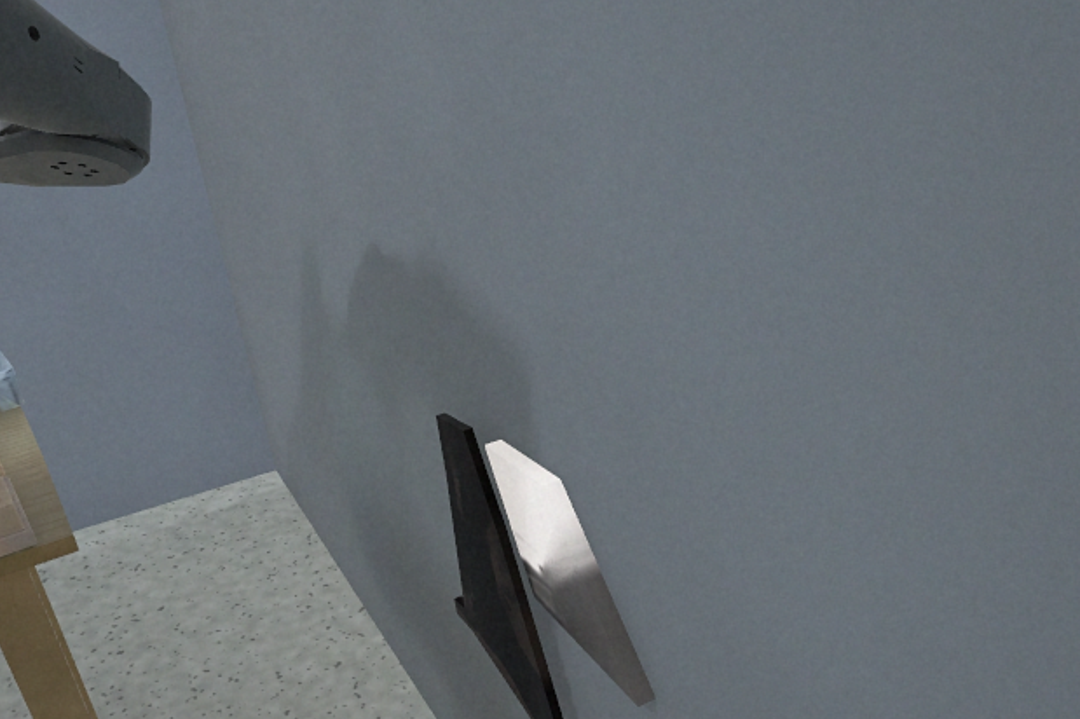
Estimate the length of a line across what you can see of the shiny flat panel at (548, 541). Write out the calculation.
Real size ≈ 26.9 cm
Edges: (505, 441), (607, 675)
Size in pixels = √((607 − 505)² + (675 − 441)²) = 255 px
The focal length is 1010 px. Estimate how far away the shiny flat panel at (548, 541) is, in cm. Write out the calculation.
Depth = focal length × real size / size in pixels = 1010 × 26.9 / 255 = 106.5 cm
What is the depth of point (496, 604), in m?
1.178
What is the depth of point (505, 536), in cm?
109.8
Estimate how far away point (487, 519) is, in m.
1.109
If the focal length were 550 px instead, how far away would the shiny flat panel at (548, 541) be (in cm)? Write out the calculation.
Depth = focal length × real size / size in pixels = 550 × 26.9 / 255 = 58.0 cm
